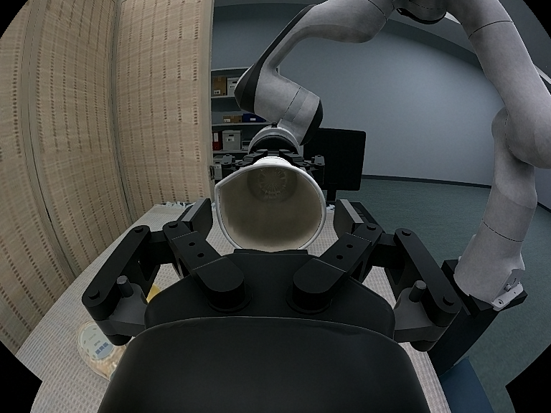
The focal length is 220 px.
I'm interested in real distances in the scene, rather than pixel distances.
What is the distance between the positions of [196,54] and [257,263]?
2.613ft

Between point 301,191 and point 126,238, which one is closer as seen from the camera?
point 126,238

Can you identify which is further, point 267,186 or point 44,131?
point 44,131

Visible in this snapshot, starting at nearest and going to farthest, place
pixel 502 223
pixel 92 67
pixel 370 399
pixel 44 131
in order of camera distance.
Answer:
pixel 370 399
pixel 502 223
pixel 44 131
pixel 92 67

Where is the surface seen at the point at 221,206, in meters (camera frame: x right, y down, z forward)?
(-0.038, 0.000, 0.151)

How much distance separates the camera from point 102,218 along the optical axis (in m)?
0.68

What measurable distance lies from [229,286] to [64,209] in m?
0.73

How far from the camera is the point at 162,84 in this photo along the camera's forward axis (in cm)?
66.1

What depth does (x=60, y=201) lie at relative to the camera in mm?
432

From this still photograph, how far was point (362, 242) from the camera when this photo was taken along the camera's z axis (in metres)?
0.08

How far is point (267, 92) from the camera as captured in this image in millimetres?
365

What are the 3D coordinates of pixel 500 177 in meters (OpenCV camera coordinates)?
(0.414, -0.054, 0.256)

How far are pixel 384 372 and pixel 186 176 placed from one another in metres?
0.86

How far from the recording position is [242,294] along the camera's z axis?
2.43 inches

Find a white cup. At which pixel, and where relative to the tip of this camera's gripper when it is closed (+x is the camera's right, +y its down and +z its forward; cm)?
[283, 192], offset (1.0, -1.5, 7.4)

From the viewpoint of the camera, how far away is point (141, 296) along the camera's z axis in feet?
0.23

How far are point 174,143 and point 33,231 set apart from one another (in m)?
0.57

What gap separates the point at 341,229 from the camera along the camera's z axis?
13.2 cm
